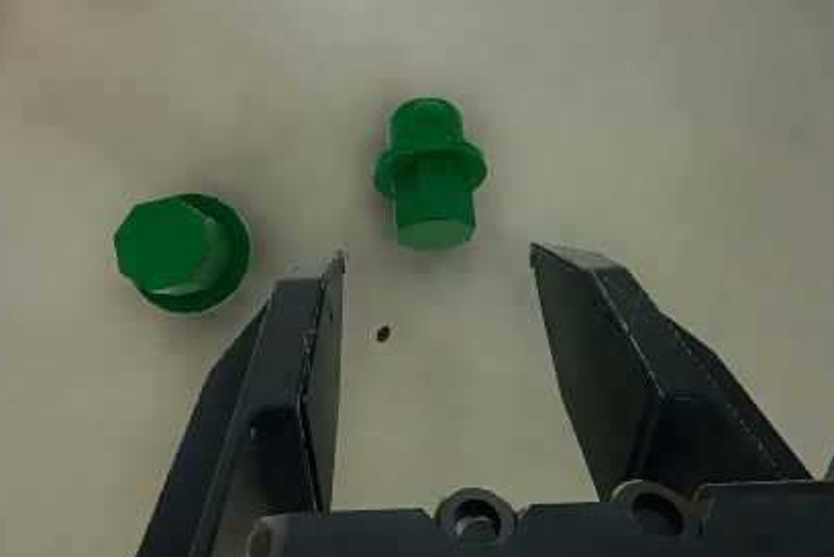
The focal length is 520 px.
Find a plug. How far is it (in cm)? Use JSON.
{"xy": [441, 166], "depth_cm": 11.1}
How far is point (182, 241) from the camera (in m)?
0.10
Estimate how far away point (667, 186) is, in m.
0.14
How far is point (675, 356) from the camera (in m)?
0.06
